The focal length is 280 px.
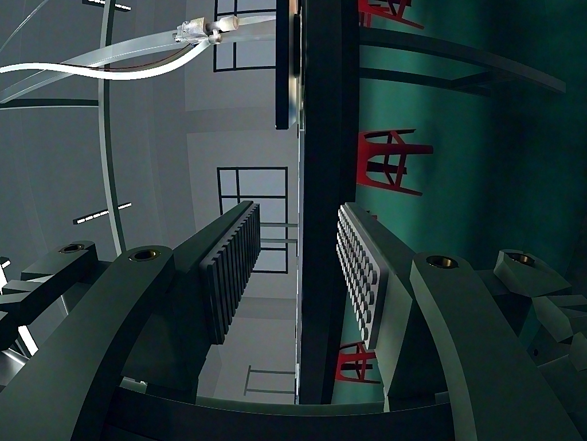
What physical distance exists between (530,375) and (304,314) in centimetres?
23.3

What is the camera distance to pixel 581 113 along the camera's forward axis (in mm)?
411

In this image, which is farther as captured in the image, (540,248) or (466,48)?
(540,248)

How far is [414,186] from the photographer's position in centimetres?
166.8

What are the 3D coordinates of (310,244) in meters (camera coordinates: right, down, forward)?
(0.013, 0.019, 0.218)

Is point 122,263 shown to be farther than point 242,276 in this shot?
No

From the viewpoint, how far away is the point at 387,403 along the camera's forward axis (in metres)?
0.047

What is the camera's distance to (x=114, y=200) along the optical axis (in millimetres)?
1287

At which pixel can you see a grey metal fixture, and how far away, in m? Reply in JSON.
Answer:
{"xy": [206, 30], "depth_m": 0.405}

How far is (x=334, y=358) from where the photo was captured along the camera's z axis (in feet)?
2.341

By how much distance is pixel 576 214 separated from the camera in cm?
46.9

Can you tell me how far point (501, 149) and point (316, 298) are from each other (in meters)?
0.976

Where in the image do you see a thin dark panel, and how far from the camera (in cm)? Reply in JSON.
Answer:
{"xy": [284, 57], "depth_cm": 14.4}

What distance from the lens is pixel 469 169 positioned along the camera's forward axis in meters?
1.033

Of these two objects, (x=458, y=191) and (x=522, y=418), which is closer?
(x=522, y=418)

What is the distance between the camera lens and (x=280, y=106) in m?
0.154

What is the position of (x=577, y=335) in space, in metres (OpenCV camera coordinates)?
(0.036, 0.014, 0.020)

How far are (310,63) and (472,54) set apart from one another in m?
0.533

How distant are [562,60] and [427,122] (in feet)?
3.304
